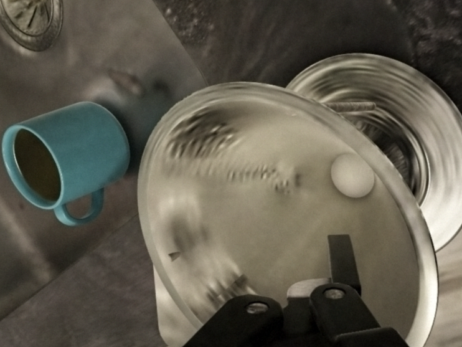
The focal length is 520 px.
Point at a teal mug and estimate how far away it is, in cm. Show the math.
Pixel: (35, 146)
Edge pixels: (15, 186), (128, 146)
Apparent size = √((128 - 15)² + (186 - 146)²) = 120 px
Physical size ≈ 11.1 cm
Distance = focal length × physical size / apparent size = 520 × 11.1 / 120 = 48.1 cm
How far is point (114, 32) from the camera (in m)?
0.481
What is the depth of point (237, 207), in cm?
20.5
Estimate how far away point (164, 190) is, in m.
0.185
